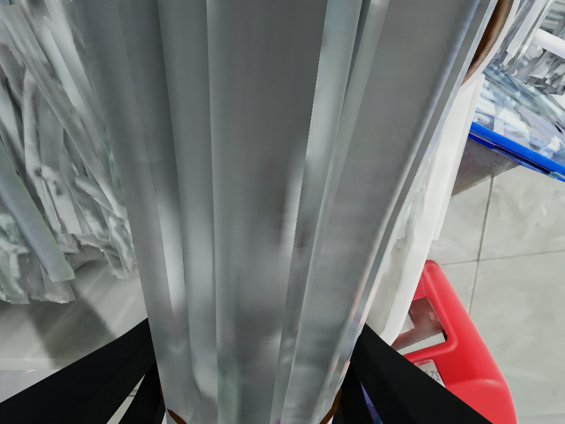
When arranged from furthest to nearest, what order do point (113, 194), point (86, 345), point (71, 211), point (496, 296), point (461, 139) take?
point (496, 296), point (86, 345), point (71, 211), point (113, 194), point (461, 139)

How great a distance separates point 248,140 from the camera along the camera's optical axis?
37 millimetres

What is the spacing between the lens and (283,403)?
76mm

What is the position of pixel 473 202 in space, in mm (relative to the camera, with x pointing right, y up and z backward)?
(485, 25, -736)

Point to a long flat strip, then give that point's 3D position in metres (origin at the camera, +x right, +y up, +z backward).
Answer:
(27,218), at (-0.273, -0.007, -0.310)

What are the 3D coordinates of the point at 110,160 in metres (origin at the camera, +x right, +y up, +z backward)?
(-0.162, 0.048, -0.272)

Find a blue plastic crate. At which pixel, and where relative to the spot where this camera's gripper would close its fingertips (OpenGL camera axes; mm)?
(502, 147), offset (343, 134, -328)

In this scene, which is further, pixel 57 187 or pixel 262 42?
pixel 57 187

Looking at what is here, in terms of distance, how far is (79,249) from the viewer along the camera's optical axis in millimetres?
351

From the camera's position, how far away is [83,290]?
469 mm

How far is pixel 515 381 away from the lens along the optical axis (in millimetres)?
1050

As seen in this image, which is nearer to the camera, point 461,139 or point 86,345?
point 461,139

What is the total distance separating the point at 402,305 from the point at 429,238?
8.7 centimetres

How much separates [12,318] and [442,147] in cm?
58.8

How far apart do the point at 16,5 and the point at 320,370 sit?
28.5cm

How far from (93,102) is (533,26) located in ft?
1.967

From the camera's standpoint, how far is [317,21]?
0.031 metres

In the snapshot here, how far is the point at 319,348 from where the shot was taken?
0.064 meters

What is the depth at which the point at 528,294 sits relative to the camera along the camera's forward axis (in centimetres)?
86.9
